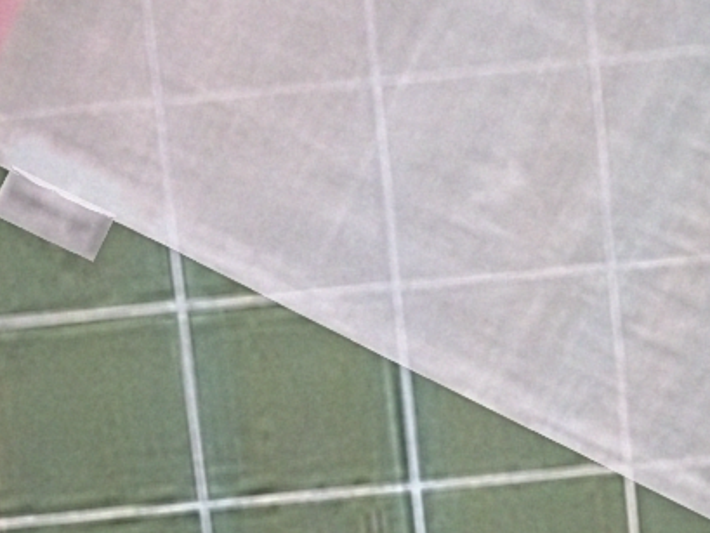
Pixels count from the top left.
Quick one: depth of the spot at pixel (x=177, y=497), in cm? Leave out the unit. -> 37.1
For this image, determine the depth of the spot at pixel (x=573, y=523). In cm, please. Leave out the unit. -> 36.6
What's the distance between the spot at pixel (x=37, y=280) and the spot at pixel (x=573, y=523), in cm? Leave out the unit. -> 13.8
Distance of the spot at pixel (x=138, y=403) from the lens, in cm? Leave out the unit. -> 36.9
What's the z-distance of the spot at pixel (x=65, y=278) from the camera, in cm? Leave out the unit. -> 36.7
